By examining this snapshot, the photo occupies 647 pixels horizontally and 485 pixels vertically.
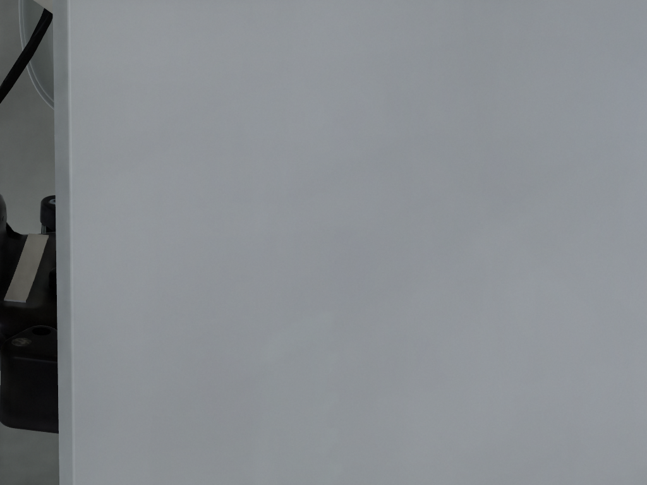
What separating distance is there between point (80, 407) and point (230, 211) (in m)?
0.07

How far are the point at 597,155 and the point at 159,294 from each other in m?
0.14

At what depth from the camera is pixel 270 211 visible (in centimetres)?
47.2

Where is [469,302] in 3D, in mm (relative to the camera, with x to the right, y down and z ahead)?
(44, 18, 515)

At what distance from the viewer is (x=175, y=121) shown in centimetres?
44.9

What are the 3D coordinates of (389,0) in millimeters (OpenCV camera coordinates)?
(18, -66, 467)

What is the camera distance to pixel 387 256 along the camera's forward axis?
0.49m

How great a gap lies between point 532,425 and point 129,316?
0.15 metres

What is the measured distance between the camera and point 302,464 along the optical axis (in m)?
0.51

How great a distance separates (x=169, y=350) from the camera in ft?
1.55

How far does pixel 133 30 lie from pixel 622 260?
7.28 inches

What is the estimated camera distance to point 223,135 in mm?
457

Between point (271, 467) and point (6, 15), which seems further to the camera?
point (6, 15)

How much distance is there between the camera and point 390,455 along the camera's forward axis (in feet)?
1.71

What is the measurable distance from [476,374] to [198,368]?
95 millimetres

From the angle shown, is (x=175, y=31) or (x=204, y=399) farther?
(x=204, y=399)

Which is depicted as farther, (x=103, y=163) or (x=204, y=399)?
(x=204, y=399)

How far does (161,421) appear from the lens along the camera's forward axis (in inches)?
18.85

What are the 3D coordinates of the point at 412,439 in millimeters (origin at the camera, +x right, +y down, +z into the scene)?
(27, 60, 523)

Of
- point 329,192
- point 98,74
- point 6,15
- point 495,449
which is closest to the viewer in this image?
point 98,74

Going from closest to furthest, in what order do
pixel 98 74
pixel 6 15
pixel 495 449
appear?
pixel 98 74 → pixel 495 449 → pixel 6 15

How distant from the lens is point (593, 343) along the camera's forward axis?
544mm

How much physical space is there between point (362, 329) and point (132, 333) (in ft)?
0.24
